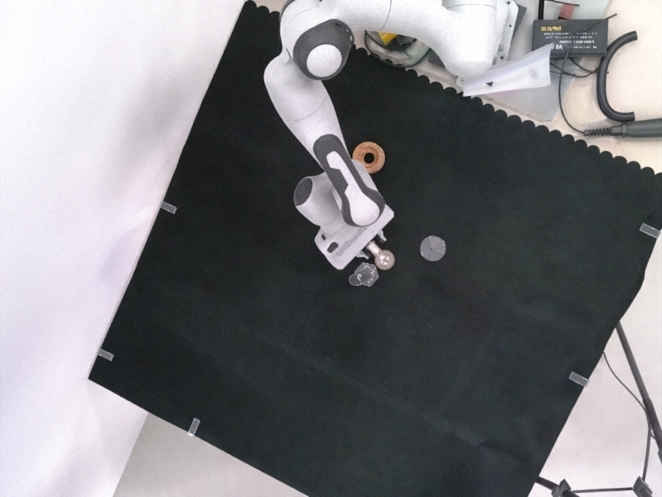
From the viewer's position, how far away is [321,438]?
1960 millimetres

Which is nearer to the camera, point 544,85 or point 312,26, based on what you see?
point 312,26

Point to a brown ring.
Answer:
(378, 162)

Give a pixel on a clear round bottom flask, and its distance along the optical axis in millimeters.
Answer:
(382, 261), 1867 millimeters

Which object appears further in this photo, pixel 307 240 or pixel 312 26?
pixel 307 240

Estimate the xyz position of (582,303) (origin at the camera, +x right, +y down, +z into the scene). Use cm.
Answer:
(62.1, 13.7, 182.8)

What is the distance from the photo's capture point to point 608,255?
5.949 ft

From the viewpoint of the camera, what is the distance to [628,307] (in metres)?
1.808

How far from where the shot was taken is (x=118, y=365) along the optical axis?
6.766 ft

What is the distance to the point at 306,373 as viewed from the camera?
1.962m

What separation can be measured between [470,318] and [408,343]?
0.173m

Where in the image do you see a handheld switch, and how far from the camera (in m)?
(626, 131), 1.765 m

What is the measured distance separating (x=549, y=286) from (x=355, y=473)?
2.293 ft

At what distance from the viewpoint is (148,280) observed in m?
2.036

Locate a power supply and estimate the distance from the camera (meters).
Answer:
[562,37], 1.775 meters

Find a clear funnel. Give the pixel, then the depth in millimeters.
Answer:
(435, 254), 1864 millimeters

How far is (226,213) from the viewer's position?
6.536 feet

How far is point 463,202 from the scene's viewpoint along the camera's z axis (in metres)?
1.875

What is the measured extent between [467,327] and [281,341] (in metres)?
0.489

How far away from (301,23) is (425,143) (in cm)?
60.0

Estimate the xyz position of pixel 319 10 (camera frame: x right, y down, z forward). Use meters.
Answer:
(-0.022, -0.454, 1.407)

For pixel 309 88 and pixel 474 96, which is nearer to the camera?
pixel 309 88
